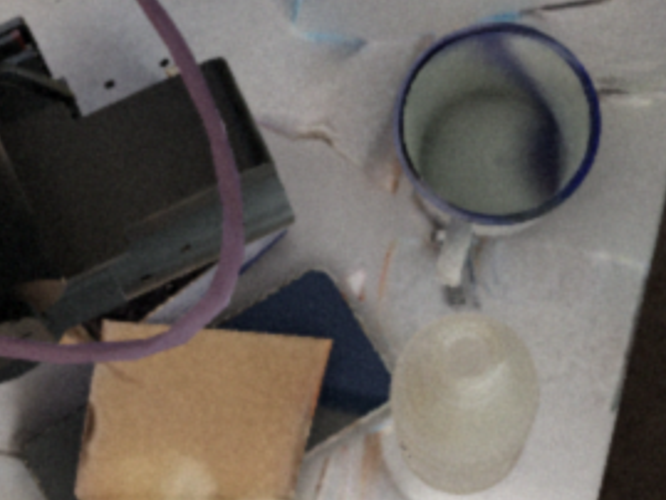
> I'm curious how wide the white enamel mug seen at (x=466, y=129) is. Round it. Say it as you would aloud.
four inches
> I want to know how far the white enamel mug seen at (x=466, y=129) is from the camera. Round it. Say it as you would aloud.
forty-six inches
